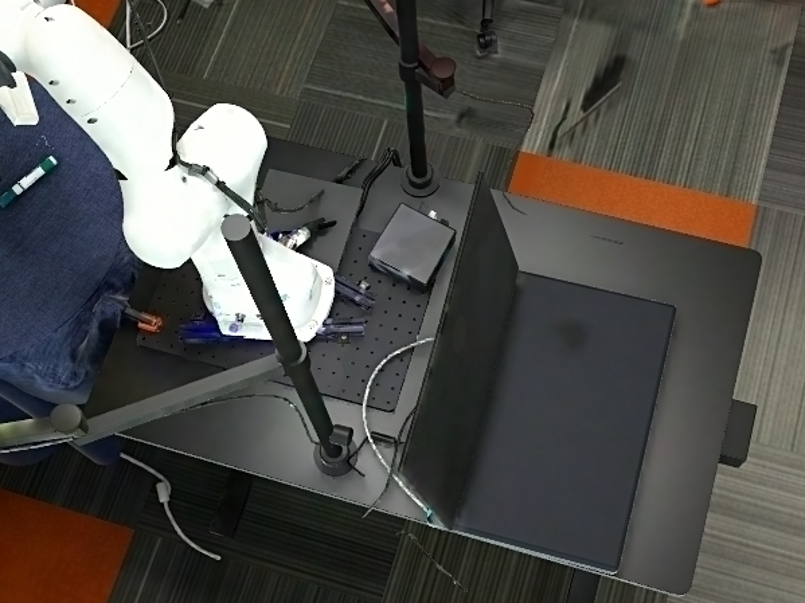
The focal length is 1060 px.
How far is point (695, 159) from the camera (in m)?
2.700
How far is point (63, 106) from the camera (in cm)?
131.1
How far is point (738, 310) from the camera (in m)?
1.736
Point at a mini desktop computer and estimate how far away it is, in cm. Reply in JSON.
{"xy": [422, 254], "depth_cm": 175.5}
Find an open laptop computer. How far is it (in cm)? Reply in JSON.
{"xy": [516, 473], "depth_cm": 163.3}
